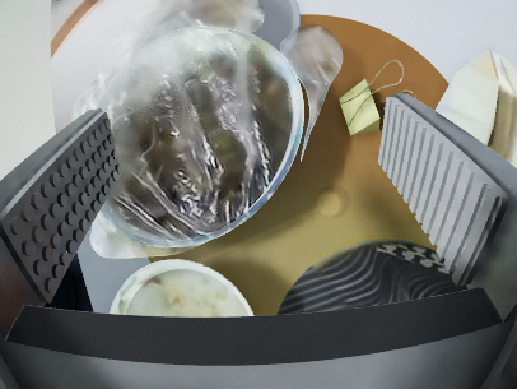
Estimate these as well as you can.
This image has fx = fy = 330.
**The small yellow-green box @ (367, 121): left or right of the hand?**
right

**The spot at (203, 92): left or right of the hand?**
left

**The spot at (200, 112): left or right of the hand?**
left

